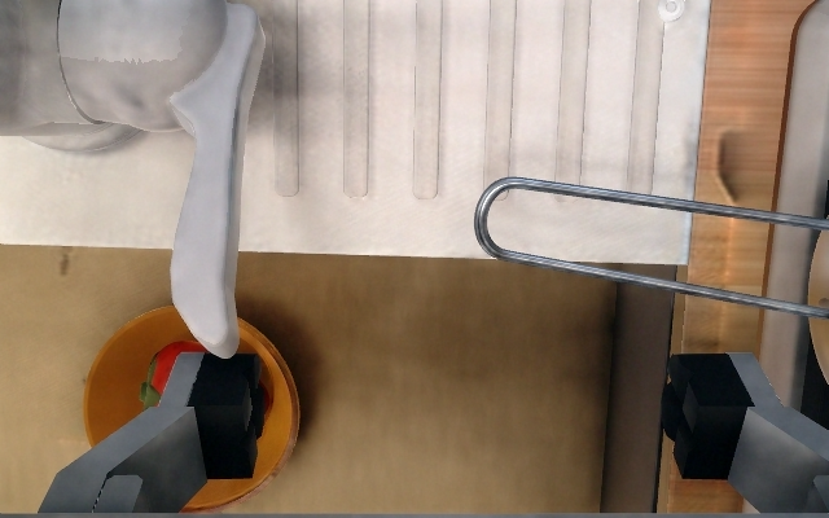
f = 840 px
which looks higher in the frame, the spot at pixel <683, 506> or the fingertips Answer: the fingertips
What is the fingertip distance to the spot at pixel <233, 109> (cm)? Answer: 6.8
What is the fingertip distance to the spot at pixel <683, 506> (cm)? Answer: 10.5
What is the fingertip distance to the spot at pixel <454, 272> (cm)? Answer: 15.4
